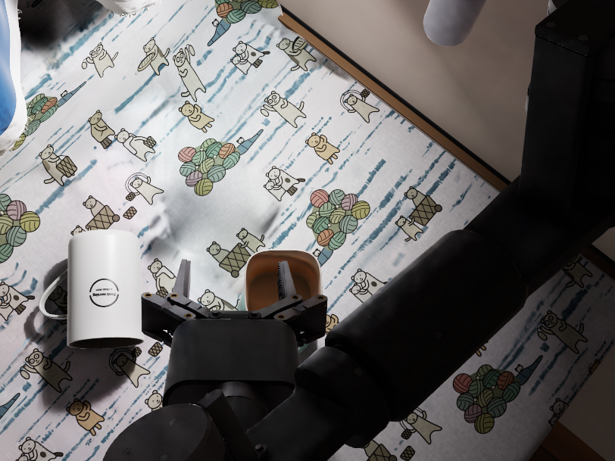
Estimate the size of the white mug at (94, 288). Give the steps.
True size ≈ 10.8 cm
Edge pixels: (44, 291), (142, 287)
Size in pixels = √((142 - 44)² + (291 - 287)²) = 98 px
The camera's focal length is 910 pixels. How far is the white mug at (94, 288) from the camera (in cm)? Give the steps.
Depth = focal length · true size / size in pixels = 910 · 10.8 / 98 = 100.3 cm
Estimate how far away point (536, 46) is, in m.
0.471
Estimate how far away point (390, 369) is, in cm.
45.5
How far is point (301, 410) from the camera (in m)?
0.466
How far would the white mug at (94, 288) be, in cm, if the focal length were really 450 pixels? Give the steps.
Depth = focal length · true size / size in pixels = 450 · 10.8 / 98 = 49.6 cm
